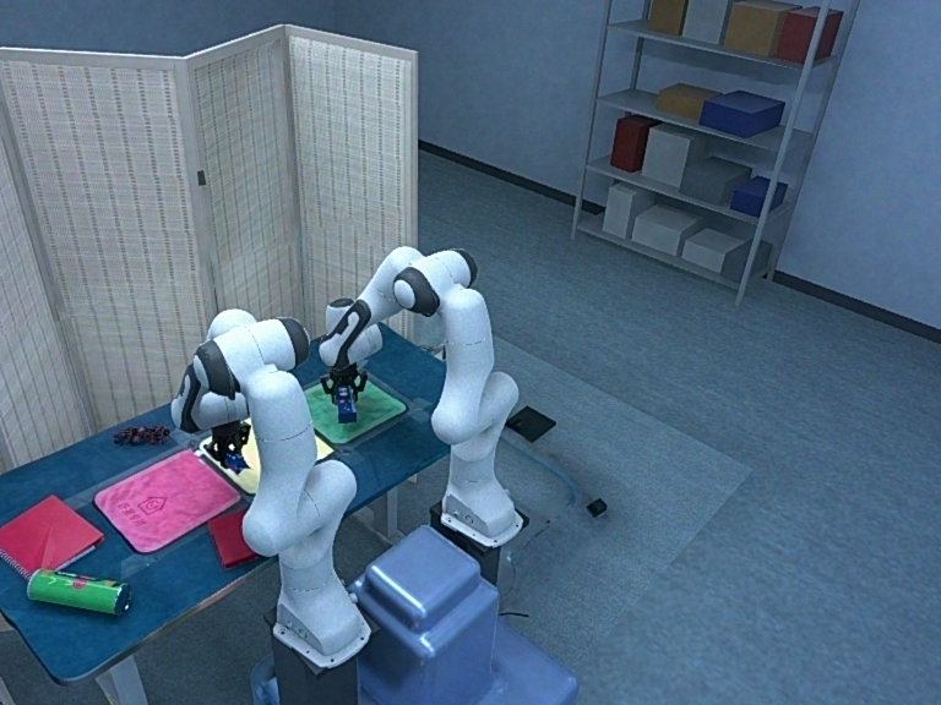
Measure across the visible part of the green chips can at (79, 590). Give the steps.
Real size ≈ 21.5 cm
Edges: (30, 582), (130, 600)
Apparent size = sqrt((130 - 30)^2 + (600 - 582)^2) = 102 px
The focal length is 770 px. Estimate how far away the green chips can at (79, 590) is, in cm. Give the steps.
Distance from the camera = focal length * real size / apparent size = 770 * 21.5 / 102 = 162.3 cm
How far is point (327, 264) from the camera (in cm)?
283.6
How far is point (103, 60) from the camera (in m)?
2.021
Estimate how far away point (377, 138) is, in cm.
244.1
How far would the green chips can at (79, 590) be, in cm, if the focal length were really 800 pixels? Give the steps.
Distance from the camera = focal length * real size / apparent size = 800 * 21.5 / 102 = 168.6 cm
